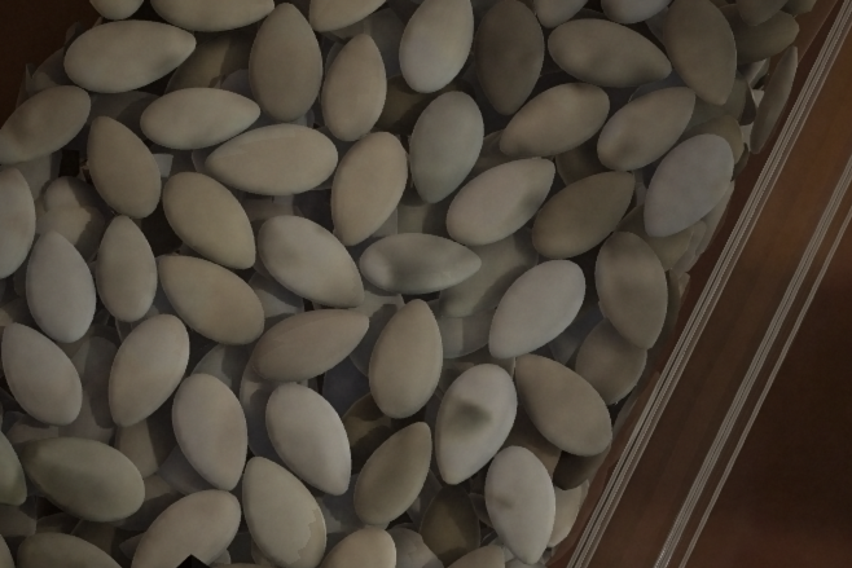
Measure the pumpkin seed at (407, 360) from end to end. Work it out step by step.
Actual span ≈ 1.7 cm
Edge pixels: (383, 411), (432, 312)
Span in the image = √((432 - 383)² + (411 - 312)²) = 110 px
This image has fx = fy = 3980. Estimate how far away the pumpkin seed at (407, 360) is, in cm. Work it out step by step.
Depth = focal length × actual span / span in the image = 3980 × 1.7 / 110 = 61.5 cm
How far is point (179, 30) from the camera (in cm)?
59.9
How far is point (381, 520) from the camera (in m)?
0.569
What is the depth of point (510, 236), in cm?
58.9
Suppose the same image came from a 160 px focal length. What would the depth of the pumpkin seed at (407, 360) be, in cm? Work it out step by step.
Depth = focal length × actual span / span in the image = 160 × 1.7 / 110 = 2.5 cm
